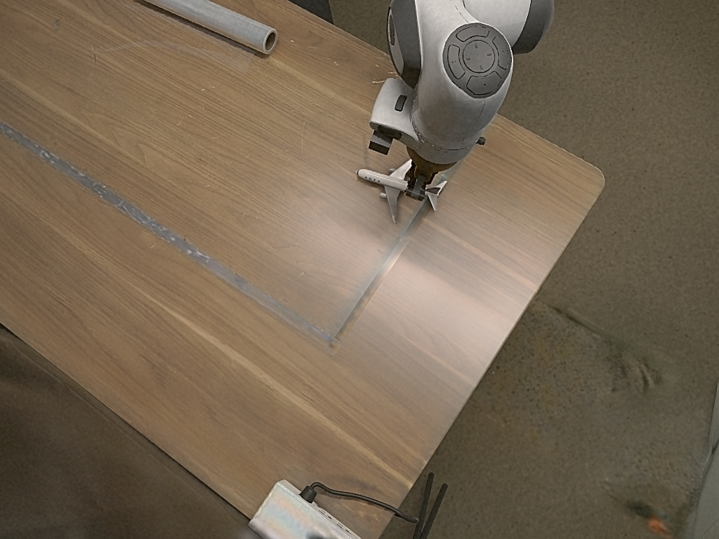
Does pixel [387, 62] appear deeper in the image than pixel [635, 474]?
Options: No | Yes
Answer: No
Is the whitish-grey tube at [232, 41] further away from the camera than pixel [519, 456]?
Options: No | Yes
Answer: No
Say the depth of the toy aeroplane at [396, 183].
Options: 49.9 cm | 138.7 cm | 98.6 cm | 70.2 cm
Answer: 98.6 cm
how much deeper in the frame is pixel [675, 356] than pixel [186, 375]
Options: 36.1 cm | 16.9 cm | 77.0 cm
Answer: 77.0 cm
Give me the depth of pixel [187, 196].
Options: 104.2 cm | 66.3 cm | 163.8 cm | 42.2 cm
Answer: 104.2 cm
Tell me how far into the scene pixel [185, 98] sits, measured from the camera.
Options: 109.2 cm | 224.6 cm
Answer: 109.2 cm
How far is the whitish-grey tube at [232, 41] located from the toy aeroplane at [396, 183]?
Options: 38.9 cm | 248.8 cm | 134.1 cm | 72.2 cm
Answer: 38.9 cm
